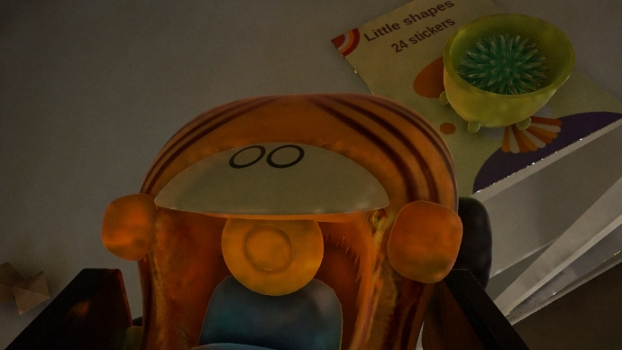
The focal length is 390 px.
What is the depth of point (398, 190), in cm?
7.4
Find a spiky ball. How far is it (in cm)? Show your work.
Location: (490, 72)
Edges: (465, 55), (540, 72)
Span in the image = sqrt((540 - 465)**2 + (72 - 55)**2) = 77 px
Real span ~ 3.9 cm
Distance from the camera = focal length * real span / span in the image = 390 * 3.9 / 77 = 19.8 cm
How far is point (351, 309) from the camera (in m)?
0.09
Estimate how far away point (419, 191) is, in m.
0.07
